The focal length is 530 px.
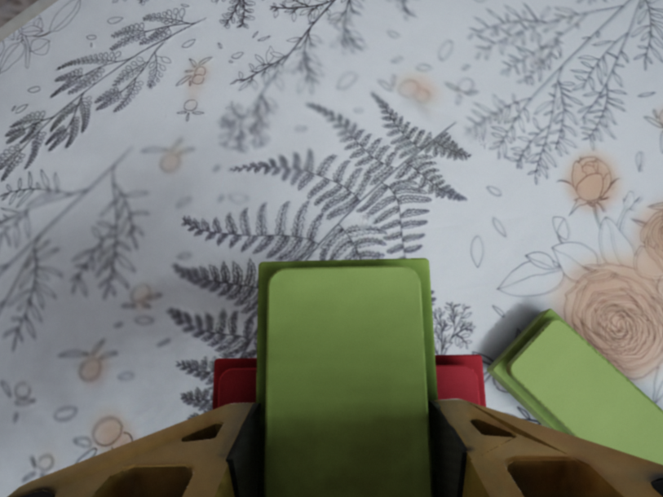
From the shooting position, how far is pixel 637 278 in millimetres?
204

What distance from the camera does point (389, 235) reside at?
212mm

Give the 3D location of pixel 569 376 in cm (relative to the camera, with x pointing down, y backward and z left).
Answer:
(4.4, -18.1, -8.2)

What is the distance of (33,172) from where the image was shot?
224mm

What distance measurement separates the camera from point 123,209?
0.717 ft

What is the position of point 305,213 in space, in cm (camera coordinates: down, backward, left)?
(-1.5, -21.5, 1.1)

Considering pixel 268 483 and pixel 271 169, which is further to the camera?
pixel 271 169

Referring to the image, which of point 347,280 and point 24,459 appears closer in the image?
point 347,280

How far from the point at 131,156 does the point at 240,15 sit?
8.1cm

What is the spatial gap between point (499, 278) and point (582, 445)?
13.7 centimetres

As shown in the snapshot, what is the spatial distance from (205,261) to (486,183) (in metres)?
0.118

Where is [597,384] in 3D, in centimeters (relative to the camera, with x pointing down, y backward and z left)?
(4.7, -18.0, -9.1)

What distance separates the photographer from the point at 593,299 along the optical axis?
20.2cm

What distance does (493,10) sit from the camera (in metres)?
0.236

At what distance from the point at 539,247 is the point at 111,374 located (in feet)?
0.571

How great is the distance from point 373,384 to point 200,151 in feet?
0.537

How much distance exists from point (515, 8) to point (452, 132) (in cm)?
6.8

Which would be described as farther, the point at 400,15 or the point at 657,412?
the point at 400,15

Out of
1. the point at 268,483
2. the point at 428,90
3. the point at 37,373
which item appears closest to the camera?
the point at 268,483

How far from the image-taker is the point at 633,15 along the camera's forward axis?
0.233 metres

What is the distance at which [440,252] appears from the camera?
20.9cm

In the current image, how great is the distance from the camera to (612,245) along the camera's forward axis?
0.207 m

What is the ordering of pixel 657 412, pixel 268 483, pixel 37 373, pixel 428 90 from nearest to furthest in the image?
pixel 268 483 → pixel 657 412 → pixel 37 373 → pixel 428 90
